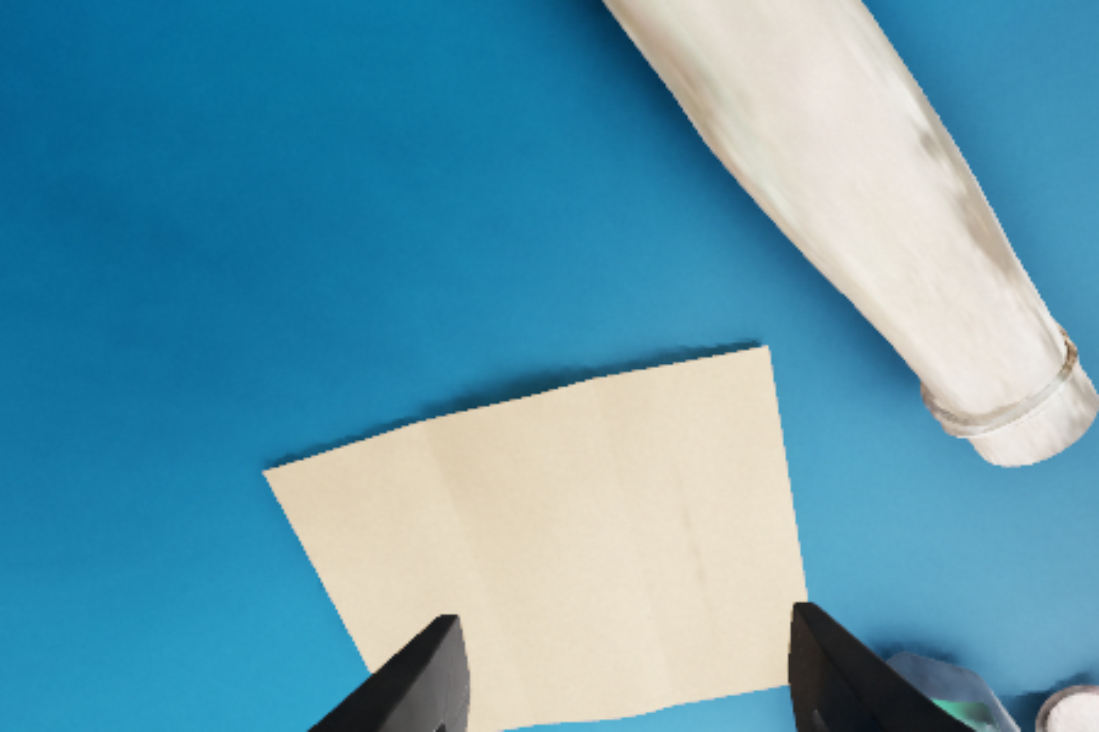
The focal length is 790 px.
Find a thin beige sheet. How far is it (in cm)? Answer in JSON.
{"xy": [424, 527], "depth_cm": 16.0}
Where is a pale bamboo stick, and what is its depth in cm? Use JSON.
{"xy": [875, 157], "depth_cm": 10.1}
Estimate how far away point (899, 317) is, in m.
0.116
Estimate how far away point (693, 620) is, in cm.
17.2
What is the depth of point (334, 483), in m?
0.154
